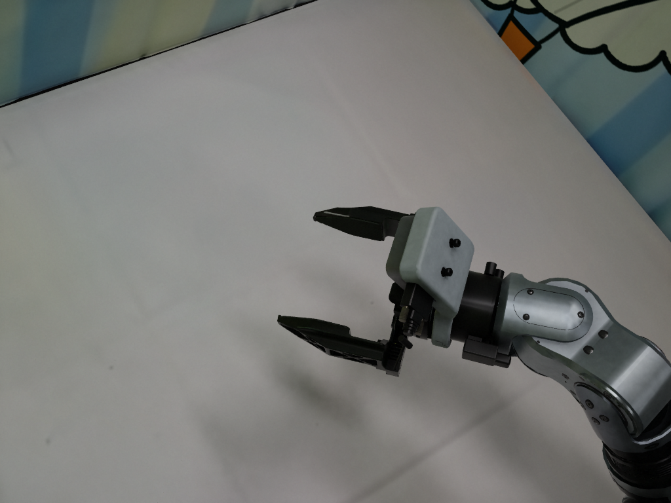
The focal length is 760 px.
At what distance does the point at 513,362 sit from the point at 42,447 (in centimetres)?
41.9

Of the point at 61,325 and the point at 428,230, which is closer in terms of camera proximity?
the point at 428,230

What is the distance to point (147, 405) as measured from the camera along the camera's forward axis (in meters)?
0.60

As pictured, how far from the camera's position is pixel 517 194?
81.9cm

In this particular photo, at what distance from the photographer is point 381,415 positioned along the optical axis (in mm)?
657

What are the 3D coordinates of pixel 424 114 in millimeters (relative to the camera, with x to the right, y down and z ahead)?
(97, -149, 827)

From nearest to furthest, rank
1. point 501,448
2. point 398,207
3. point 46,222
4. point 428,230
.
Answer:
point 428,230, point 46,222, point 501,448, point 398,207

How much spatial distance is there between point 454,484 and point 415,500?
0.04 m

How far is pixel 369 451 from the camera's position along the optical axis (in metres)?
0.64

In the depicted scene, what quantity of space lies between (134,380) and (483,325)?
282 mm

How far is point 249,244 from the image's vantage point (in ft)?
2.26

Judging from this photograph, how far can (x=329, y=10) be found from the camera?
0.85 m

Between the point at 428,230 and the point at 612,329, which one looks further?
the point at 612,329

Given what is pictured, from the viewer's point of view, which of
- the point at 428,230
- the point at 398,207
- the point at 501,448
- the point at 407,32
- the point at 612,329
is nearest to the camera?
the point at 428,230

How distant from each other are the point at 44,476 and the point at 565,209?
22.79 inches

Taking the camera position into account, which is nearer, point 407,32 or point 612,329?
point 612,329

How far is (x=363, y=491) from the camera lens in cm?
62.3

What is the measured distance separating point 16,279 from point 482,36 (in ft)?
1.96

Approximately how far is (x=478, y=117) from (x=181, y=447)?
0.49 m

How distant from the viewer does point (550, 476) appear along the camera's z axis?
0.68 meters

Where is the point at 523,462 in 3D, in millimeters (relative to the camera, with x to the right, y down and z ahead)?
(168, 189, 681)

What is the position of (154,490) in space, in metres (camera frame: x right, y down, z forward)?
(-0.136, 0.179, 0.572)

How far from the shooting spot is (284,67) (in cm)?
79.3
